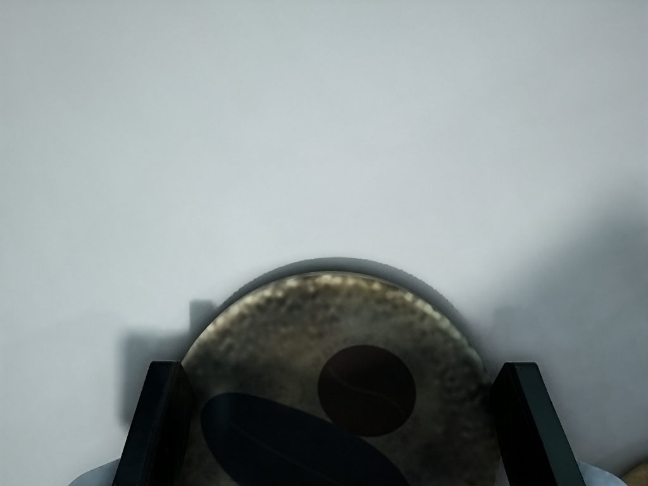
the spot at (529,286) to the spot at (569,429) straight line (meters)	0.048
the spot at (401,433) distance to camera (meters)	0.126
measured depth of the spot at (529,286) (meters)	0.132
